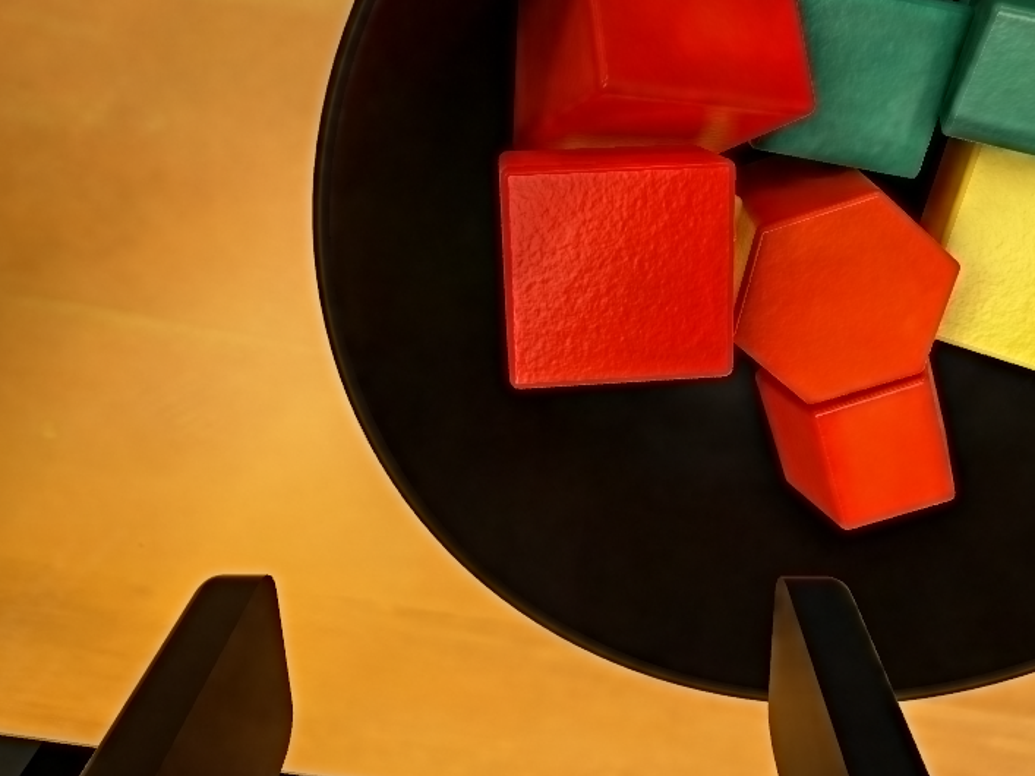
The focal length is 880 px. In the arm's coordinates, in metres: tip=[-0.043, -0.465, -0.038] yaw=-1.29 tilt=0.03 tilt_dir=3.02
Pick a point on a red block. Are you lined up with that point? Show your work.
Red block: pixel (584, 246)
Where the gripper would land: (547, 377)
Error right in the picture ≈ 0.007 m
Error up in the picture ≈ 0.023 m
Picture right, in the arm's axes = (cos(yaw), sin(yaw)) = (cos(-1.29), sin(-1.29)) = (0.277, -0.961)
Picture up, in the arm's axes = (-sin(yaw), cos(yaw)) = (0.961, 0.277)
Move = error right × picture right + error up × picture up = 0.007 × (0.277, -0.961) + 0.023 × (0.961, 0.277) = (0.024, 0.000) m
Target = tip + move = (-0.043, -0.465) + (0.024, 0.000) = (-0.019, -0.465) m
Distance to move = √(0.024² + 0.000²) = 0.024 m
Lined up (within 0.02 m)? 0.024 ≥ 0.02, so no
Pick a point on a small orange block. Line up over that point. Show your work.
Small orange block: pixel (890, 464)
Where the gripper would land: (547, 377)
Error right in the picture ≈ 0.065 m
Error up in the picture ≈ -0.025 m
Picture right, in the arm's axes = (cos(yaw), sin(yaw)) = (cos(-1.29), sin(-1.29)) = (0.277, -0.961)
Picture up, in the arm's axes = (-sin(yaw), cos(yaw)) = (0.961, 0.277)
Move = error right × picture right + error up × picture up = 0.065 × (0.277, -0.961) + (-0.025) × (0.961, 0.277) = (-0.006, -0.069) m
Target = tip + move = (-0.043, -0.465) + (-0.006, -0.069) = (-0.049, -0.534) m
Distance to move = √((-0.006)² + (-0.069)²) = 0.069 m
Already lined up (within 0.02 m)? 0.069 ≥ 0.02, so no
